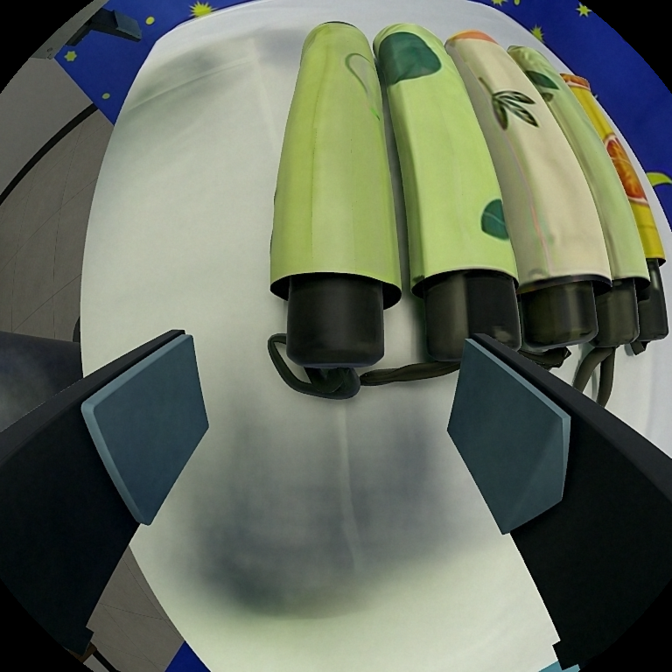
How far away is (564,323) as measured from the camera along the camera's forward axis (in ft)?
0.329

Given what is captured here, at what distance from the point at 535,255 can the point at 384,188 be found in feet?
0.250

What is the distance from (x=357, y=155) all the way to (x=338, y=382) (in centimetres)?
9.3

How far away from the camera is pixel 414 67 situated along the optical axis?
107 millimetres

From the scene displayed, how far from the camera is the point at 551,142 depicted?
0.319 feet

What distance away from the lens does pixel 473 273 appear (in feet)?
0.330

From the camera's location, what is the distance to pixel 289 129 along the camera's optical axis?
10.5 centimetres

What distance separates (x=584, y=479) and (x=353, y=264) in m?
0.085

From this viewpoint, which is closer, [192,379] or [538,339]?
[192,379]

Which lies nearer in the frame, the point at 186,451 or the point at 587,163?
the point at 186,451

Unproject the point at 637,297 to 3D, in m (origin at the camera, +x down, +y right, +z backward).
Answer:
(-0.027, 0.212, -0.118)

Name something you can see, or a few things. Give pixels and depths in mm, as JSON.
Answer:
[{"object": "folded umbrella", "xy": [328, 322], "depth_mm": 96}, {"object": "light green cylinder", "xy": [450, 134], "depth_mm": 97}]

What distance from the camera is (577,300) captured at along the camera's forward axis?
0.322ft

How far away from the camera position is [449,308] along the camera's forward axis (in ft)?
0.347

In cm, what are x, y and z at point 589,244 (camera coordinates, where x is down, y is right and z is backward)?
(-4.2, 11.7, -9.0)

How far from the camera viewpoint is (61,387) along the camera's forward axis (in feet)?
0.514

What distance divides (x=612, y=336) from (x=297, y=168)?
0.184 meters

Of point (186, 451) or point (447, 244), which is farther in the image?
point (447, 244)
